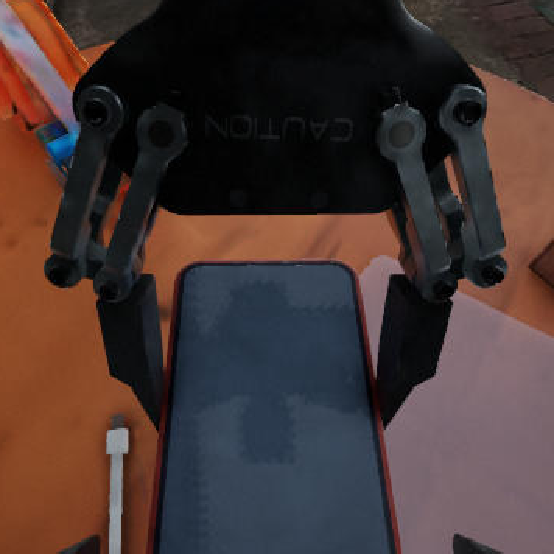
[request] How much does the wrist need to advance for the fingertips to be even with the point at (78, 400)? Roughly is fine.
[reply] The point at (78, 400): 11 cm.
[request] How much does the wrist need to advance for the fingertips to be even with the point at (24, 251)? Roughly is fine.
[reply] The point at (24, 251): 16 cm.
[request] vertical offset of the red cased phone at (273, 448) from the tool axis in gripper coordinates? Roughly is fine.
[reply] You'd move 2 cm up.
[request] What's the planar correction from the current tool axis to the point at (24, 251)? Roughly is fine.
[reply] Move the gripper 16 cm left and 11 cm up.
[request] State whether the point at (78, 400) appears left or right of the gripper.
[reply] That's left.
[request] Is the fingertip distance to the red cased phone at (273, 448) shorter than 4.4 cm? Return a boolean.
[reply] true
